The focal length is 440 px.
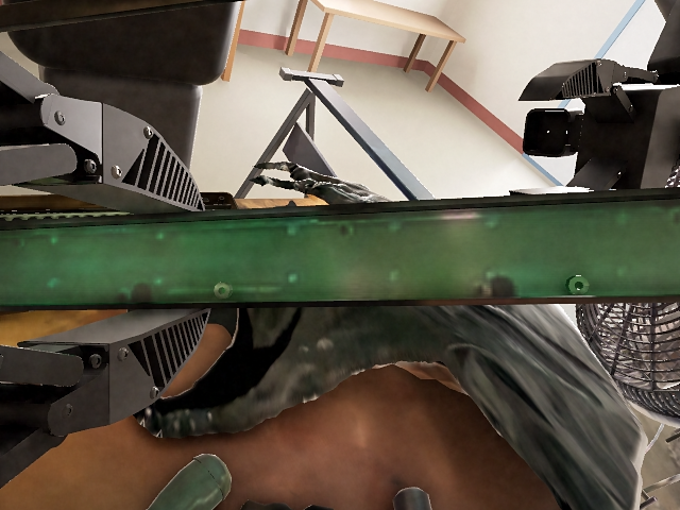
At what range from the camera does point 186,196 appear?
164mm

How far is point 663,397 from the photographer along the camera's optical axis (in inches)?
23.55

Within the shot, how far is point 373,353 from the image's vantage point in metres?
0.36

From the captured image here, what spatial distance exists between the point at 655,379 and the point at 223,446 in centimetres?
60.4

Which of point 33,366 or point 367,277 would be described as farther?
point 367,277

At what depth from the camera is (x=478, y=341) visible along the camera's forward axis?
14.61 inches

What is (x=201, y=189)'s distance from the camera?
169.4 centimetres

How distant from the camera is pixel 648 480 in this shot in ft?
4.80

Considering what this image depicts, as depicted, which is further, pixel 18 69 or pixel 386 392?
pixel 386 392

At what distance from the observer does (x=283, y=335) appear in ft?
1.20

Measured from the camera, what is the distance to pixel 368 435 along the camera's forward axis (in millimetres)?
377

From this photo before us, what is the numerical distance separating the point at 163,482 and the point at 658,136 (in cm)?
43.3

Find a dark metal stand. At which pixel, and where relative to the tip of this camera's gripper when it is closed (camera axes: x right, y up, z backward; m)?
(295, 152), offset (-0.077, 0.337, -1.244)

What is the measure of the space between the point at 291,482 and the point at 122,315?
0.23 metres

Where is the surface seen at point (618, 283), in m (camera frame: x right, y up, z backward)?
(0.093, -0.009, -0.146)

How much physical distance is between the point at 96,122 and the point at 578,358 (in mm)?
460

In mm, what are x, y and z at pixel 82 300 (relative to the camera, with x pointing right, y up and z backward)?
(-105, -18, -178)

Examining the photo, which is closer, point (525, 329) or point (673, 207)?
point (673, 207)
